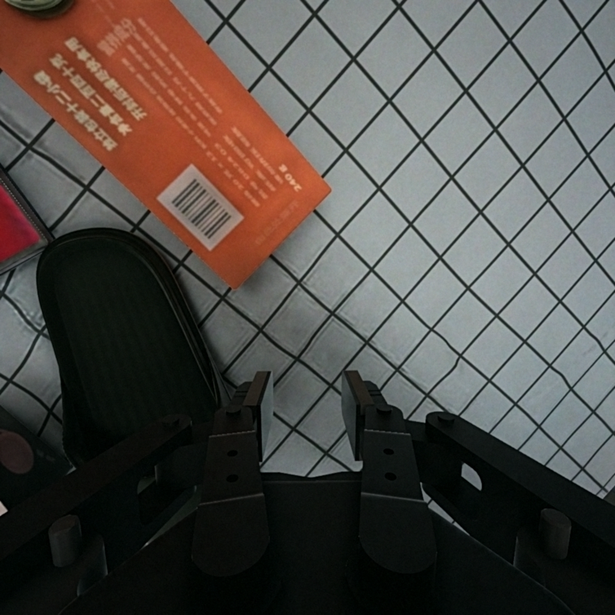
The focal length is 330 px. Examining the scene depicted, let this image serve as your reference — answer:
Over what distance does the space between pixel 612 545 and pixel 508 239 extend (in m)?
0.265

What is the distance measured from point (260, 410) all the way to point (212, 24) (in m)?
0.243

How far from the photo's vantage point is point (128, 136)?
174mm

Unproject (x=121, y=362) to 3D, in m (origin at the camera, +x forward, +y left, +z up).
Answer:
(0.229, 0.128, -0.038)

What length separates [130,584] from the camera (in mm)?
55

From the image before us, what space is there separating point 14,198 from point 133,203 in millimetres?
64

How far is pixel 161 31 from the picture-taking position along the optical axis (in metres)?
0.168

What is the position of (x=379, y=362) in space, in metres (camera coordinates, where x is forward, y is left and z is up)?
(0.279, -0.060, -0.046)

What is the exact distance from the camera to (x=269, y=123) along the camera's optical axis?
18.5cm

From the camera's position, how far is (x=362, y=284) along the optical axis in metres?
0.265

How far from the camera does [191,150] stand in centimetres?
18.0

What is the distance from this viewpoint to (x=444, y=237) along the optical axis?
0.884ft

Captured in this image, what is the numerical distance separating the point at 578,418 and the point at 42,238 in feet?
1.539

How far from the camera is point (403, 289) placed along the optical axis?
271 millimetres

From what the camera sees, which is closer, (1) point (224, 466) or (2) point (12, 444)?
(1) point (224, 466)

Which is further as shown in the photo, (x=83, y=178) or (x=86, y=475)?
(x=83, y=178)

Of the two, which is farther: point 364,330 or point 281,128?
point 364,330
